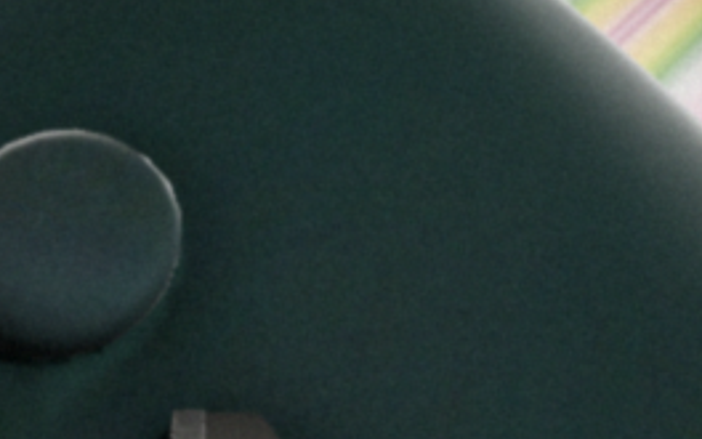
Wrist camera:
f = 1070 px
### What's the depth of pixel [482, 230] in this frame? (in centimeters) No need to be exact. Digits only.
7

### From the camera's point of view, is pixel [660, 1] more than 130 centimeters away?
nope

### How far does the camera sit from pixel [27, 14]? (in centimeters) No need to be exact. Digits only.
8

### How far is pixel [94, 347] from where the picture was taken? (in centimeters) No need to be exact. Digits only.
6

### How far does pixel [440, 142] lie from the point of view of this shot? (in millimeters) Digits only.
72

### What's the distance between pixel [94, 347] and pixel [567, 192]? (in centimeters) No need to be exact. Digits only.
3

